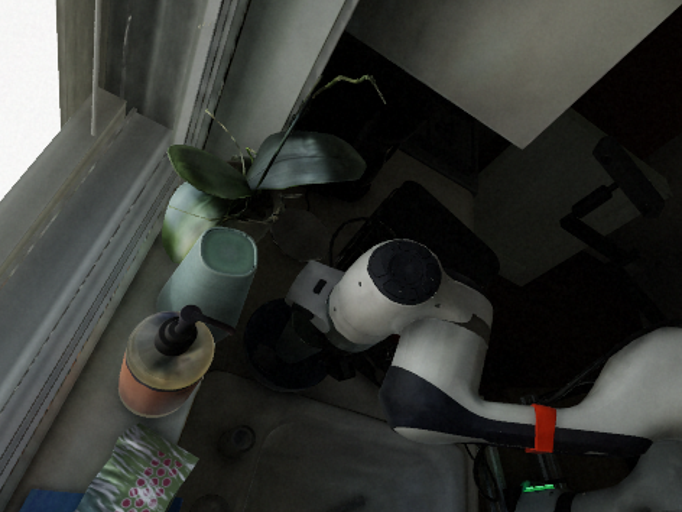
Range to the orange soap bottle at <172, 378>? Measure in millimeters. The distance from the camera to the orange soap bottle at <172, 378> is 343 mm.
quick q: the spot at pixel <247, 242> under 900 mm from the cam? Yes.
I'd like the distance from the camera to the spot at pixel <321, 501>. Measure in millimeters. In camera coordinates, the spot at pixel <321, 501> has a depth of 880 mm.
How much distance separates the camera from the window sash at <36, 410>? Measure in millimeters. The window sash at <36, 410> has a depth from the camera of 348 mm.
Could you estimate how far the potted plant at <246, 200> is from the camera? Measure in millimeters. The potted plant at <246, 200> has a depth from the camera of 490 mm.
